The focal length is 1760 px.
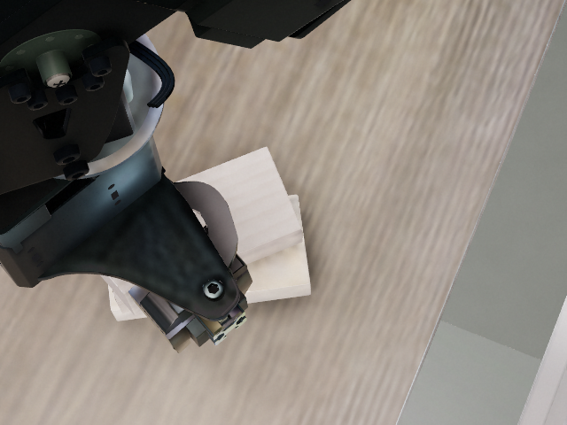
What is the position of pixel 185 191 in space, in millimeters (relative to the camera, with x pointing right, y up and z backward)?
(-25, 5, -447)

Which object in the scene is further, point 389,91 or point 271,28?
point 389,91

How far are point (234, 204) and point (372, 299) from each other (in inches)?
2.21

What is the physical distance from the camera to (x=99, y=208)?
424 mm

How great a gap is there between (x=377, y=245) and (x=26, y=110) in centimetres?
22.8

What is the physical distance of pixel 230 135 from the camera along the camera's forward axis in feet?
1.857

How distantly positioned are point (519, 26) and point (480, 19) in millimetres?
13

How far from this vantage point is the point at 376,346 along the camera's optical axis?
0.545 m

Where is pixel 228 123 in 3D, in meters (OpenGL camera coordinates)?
(-0.018, 0.029, -0.567)

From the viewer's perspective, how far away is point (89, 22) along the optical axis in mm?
326

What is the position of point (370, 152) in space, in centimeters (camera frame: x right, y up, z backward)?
(2.8, 1.9, -56.3)

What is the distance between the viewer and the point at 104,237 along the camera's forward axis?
0.435 meters

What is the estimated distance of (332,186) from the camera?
1.837 ft

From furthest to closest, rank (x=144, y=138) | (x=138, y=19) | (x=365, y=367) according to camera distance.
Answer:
(x=365, y=367) > (x=144, y=138) > (x=138, y=19)

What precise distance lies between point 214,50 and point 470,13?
0.278 feet

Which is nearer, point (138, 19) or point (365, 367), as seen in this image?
point (138, 19)

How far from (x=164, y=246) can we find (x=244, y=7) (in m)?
0.144

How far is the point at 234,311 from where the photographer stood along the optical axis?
0.447 m

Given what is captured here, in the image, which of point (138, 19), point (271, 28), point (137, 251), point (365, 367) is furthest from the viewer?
point (365, 367)

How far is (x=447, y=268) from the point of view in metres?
0.551

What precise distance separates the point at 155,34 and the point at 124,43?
0.248m

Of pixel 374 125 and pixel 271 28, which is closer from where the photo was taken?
pixel 271 28

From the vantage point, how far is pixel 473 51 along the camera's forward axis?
57.1 cm
